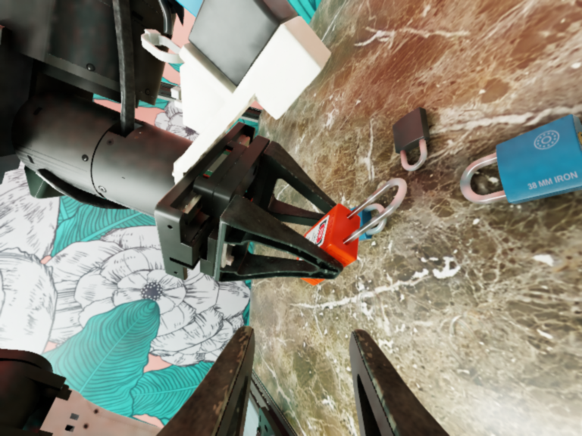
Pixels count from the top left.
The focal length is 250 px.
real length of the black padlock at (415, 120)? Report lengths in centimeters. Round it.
5 centimeters
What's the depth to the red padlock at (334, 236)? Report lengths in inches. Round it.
6 inches
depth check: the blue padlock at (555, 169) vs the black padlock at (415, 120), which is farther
the black padlock
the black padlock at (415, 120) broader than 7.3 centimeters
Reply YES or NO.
NO
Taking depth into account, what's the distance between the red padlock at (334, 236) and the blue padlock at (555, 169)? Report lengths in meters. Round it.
0.12 meters
